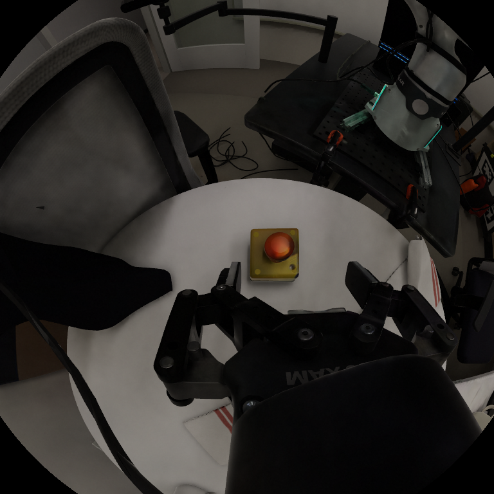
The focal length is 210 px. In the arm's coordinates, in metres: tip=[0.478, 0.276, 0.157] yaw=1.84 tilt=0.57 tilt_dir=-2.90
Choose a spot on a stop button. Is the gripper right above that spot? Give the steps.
Stop button: at (269, 248)
Where the gripper would land: (277, 276)
Gap right in the picture ≈ -0.014 m
Gap up in the picture ≈ 0.034 m
Picture right, in the arm's axes = (cos(yaw), sin(yaw)) = (cos(1.84), sin(1.84)) = (-0.266, 0.964)
Picture up, in the arm's axes = (-sin(yaw), cos(yaw)) = (-0.964, -0.266)
Move = gap right × picture right + gap up × picture up = -0.014 × (-0.266, 0.964) + 0.034 × (-0.964, -0.266) = (-0.029, -0.023) m
Target = tip + move = (0.478, 0.276) + (-0.029, -0.023) = (0.449, 0.253) m
Length of the move = √((-0.029)² + (-0.023)²) = 0.037 m
Lined up (within 0.02 m)? 0.037 ≥ 0.02, so no
